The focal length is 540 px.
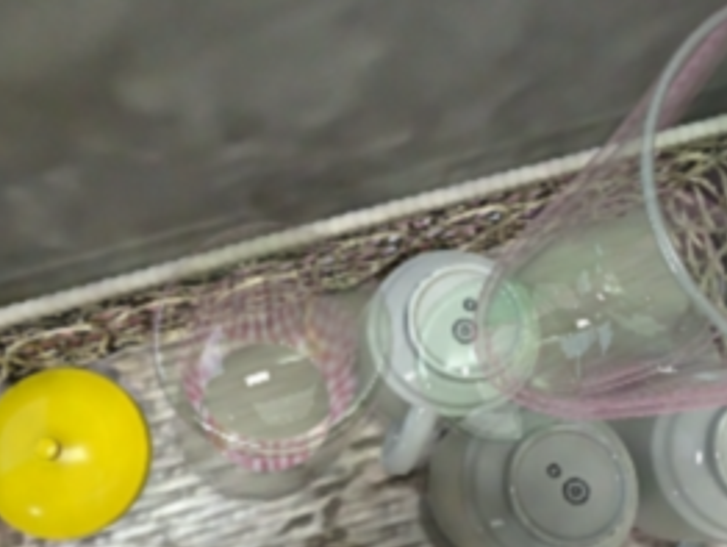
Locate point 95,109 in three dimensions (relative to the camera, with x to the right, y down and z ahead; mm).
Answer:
(-84, -45, 169)

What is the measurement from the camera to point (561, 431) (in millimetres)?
234

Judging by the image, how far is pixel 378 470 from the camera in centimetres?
26.7

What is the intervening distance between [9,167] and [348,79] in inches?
4.58

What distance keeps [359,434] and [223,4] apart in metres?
0.193

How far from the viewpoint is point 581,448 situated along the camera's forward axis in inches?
9.22

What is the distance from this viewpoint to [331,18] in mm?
181

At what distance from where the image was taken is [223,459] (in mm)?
253

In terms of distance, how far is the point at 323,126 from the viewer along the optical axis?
8.84 inches

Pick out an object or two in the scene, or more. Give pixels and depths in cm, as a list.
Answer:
- yellow lid (70,420): 22.5 cm
- white cup (531,495): 22.2 cm

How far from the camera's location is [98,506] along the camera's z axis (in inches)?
8.54

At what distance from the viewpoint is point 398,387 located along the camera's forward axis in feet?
0.796

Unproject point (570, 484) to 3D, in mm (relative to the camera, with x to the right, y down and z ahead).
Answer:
(81, 92, 227)
